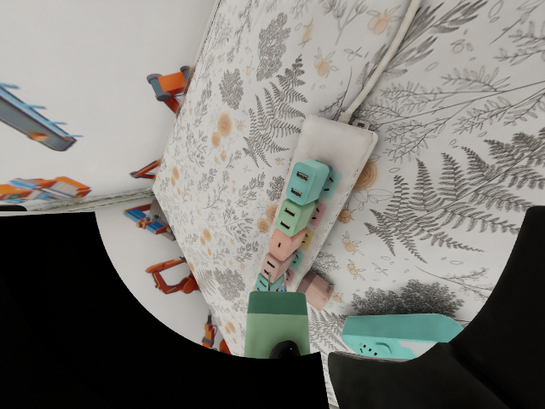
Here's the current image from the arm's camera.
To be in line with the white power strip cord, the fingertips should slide 97 mm to the right.
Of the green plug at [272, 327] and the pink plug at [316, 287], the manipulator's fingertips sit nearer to the green plug.
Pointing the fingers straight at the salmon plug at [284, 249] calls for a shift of 15 mm to the right and 19 mm up.
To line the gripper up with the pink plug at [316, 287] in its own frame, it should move 65 mm to the right and 51 mm down.
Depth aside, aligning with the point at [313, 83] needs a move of 51 mm to the right and 222 mm up.
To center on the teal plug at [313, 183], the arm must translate right.
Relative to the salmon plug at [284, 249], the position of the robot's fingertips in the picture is lower.
